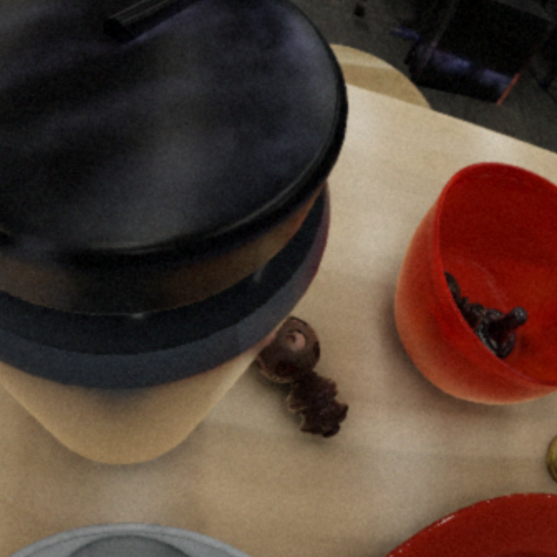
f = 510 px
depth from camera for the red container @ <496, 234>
around 13.0 inches

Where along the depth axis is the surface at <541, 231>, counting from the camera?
around 12.3 inches

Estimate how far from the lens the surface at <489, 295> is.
around 13.2 inches

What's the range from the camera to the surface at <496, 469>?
around 11.1 inches

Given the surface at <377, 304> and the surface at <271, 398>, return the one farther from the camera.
the surface at <377, 304>

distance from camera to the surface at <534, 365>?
around 11.9 inches

